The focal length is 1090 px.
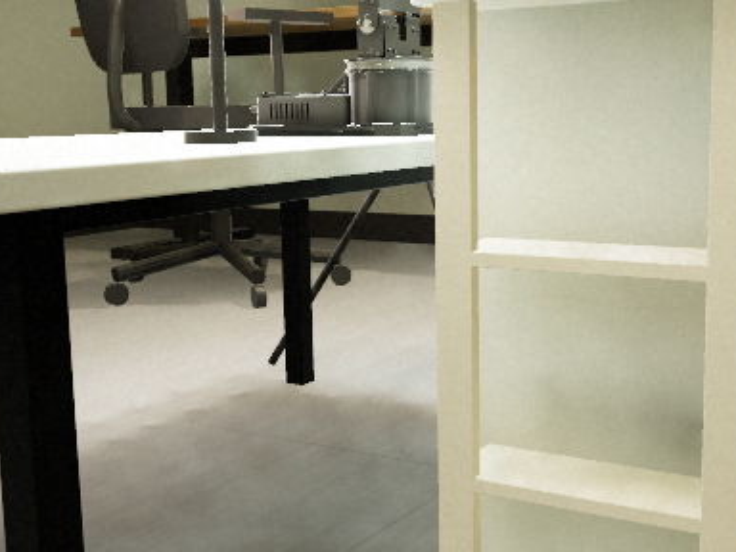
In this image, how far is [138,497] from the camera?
4.440ft

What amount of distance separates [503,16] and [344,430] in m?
0.903

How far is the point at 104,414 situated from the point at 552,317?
1064 mm

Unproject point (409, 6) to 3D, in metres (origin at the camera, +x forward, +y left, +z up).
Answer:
(1.195, -0.045, 0.295)

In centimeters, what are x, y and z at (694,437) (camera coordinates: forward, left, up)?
(78.8, -23.8, -11.8)

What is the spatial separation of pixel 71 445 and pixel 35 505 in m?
0.043

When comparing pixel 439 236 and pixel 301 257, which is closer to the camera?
pixel 439 236

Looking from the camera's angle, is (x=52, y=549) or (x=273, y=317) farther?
(x=273, y=317)

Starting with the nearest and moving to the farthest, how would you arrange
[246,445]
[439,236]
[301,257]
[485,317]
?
[439,236] → [485,317] → [246,445] → [301,257]

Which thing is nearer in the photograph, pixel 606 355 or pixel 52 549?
pixel 52 549

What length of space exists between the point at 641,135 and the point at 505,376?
219 mm

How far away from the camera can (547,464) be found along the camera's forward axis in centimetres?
82.7

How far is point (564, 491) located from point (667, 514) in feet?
0.252

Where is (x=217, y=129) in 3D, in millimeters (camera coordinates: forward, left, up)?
(1042, 143, 139)

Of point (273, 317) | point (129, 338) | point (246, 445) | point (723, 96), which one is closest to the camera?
point (723, 96)

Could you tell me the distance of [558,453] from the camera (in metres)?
0.850

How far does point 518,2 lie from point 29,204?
1.199 feet

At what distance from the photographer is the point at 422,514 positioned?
127.0cm

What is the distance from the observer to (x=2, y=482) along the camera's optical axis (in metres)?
0.712

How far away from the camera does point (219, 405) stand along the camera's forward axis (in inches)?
69.43

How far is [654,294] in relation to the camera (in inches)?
31.09

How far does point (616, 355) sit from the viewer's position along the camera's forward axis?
81.3 cm

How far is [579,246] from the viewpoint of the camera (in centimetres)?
79.3
